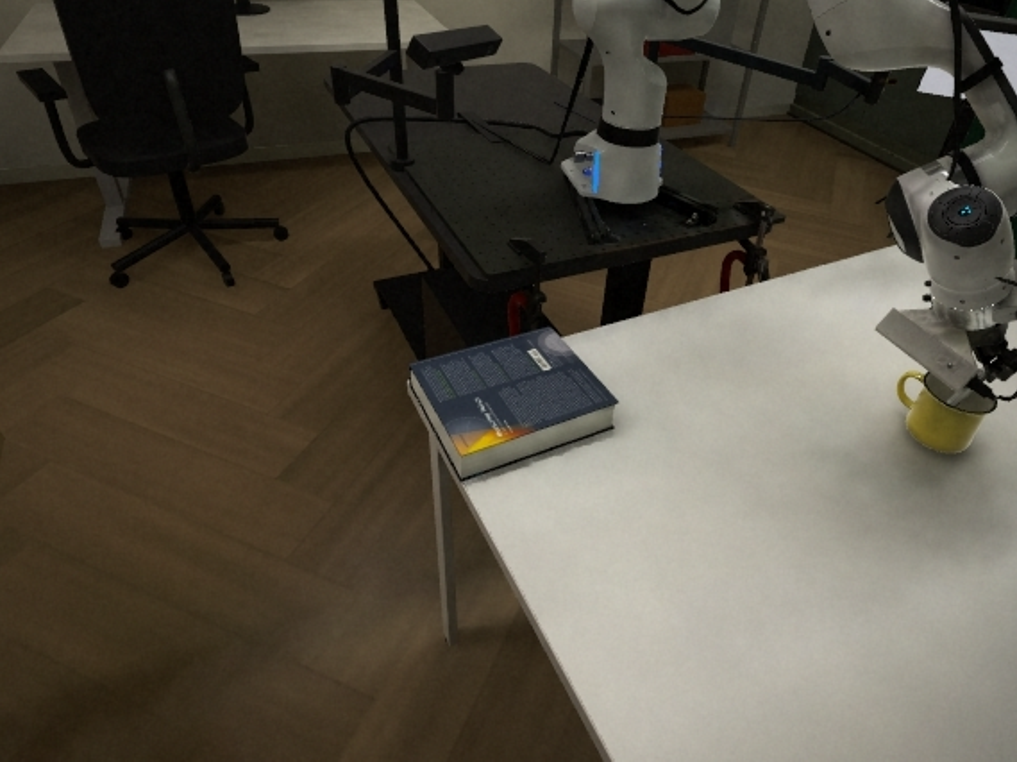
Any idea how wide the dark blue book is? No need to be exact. Roughly 10 inches.
